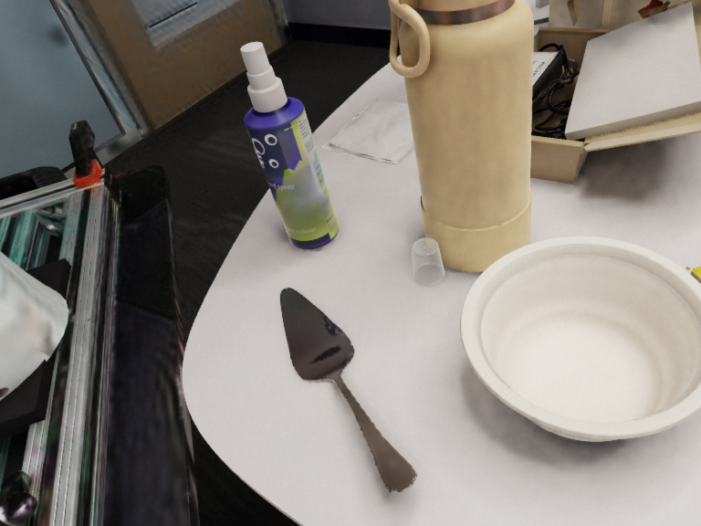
**Depth of the metal utensil at (320, 359) from the viewer (millimetres)? Just the number.**
421

**Depth of the white bowl at (569, 302) from the viewer (millimetres)? Just the number.**
393

**Depth of pixel (44, 221) from the viewer (millimetres)? Just the number.**
609

